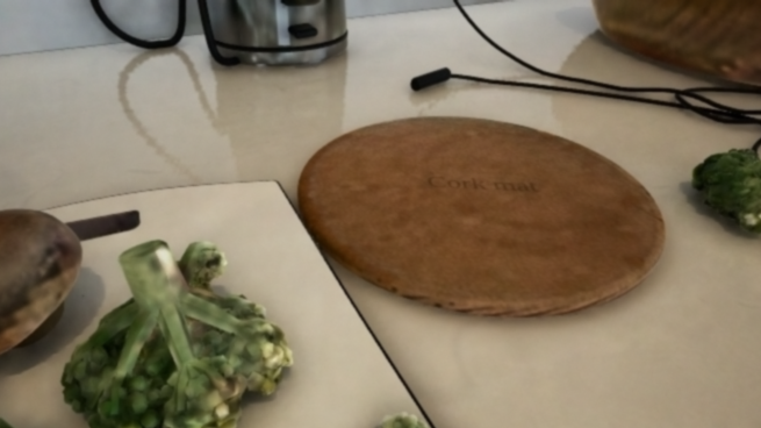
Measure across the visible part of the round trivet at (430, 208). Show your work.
Actual size ≈ 17.3 cm
Endpoints: (297, 186), (664, 247)
Size in the image = sqrt((664 - 297)^2 + (247 - 186)^2) = 372 px
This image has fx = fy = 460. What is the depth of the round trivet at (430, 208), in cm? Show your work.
Distance = focal length * actual size / size in the image = 460 * 17.3 / 372 = 21.4 cm
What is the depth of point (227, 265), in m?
0.188
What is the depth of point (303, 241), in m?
0.202
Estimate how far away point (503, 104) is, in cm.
35.9
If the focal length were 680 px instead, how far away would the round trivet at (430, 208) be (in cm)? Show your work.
Distance = focal length * actual size / size in the image = 680 * 17.3 / 372 = 31.6 cm
